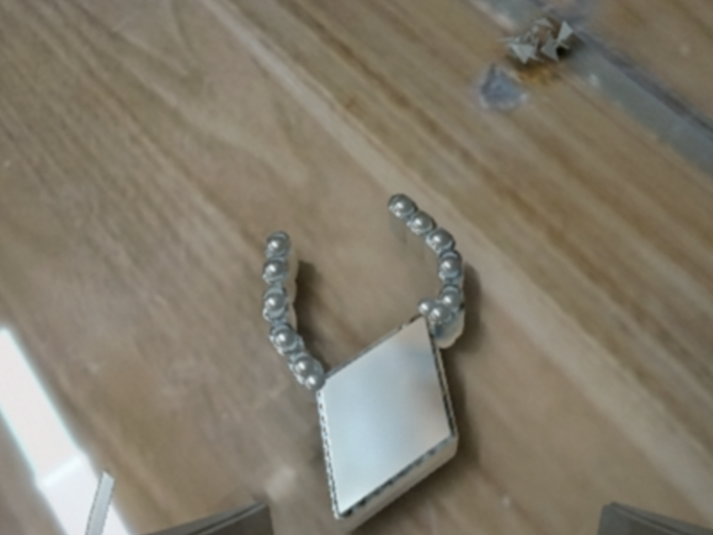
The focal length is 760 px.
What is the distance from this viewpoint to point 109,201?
230 mm

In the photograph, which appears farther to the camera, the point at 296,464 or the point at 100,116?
the point at 100,116

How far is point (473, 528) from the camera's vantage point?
0.571 ft

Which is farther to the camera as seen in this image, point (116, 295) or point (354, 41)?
point (354, 41)

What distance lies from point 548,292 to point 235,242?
8.9cm

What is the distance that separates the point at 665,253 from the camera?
20.6 centimetres

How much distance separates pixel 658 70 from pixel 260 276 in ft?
0.472

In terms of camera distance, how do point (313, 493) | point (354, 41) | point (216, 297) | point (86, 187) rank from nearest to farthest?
point (313, 493), point (216, 297), point (86, 187), point (354, 41)

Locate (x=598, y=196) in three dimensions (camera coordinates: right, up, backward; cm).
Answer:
(7.1, 2.1, -21.7)

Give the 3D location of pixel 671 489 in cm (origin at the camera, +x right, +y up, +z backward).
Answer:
(7.5, -5.3, -17.4)

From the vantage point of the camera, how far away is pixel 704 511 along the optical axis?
0.560ft

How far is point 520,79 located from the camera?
24.2cm

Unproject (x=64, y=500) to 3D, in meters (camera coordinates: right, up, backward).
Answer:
(-0.069, -0.056, -0.187)

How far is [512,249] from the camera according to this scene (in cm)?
21.1

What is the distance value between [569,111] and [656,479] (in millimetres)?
116

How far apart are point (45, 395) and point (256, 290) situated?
5.9 centimetres

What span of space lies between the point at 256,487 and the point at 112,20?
0.562ft

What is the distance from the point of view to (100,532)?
18.2 centimetres

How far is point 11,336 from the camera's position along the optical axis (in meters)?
0.210

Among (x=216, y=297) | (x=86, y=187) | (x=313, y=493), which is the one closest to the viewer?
(x=313, y=493)

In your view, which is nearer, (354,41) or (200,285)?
(200,285)

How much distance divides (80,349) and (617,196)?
15.5 cm

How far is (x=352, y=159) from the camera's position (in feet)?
0.758
